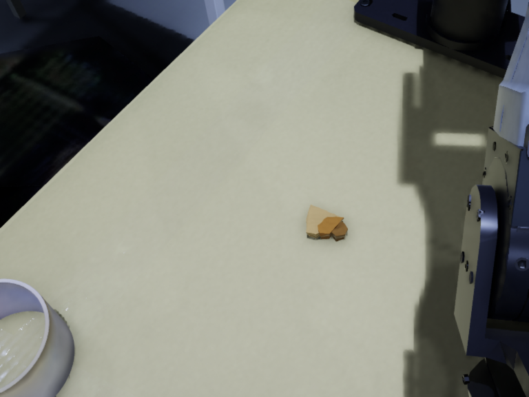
What's the physical length of the brown angular chunks at (317, 224)?
=> 33 mm.
Is the pale hollow cylinder at (56, 346) farther from the camera than the brown angular chunks at (317, 224), or is it the other way around?
=> The brown angular chunks.
Straight-line distance, the pale hollow cylinder at (56, 346) to the brown angular chunks at (317, 224)?
=> 202 mm.
